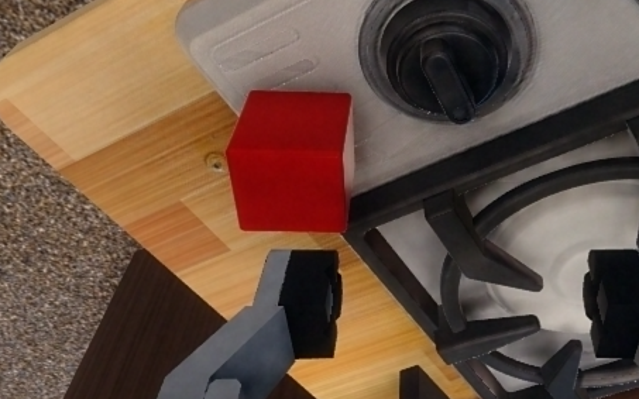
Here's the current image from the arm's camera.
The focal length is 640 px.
<question>What's the camera-distance offset of the spot at pixel (312, 85) beyond the spot at pixel (588, 288)?</question>
<answer>4.8 cm.</answer>
<question>the spot at pixel (597, 309) further from lens than the red cube at (287, 164)</question>
<answer>Nope.</answer>
<question>Tell me the distance between the red cube at (287, 164) and the spot at pixel (127, 138).</question>
<answer>7.9 cm.</answer>
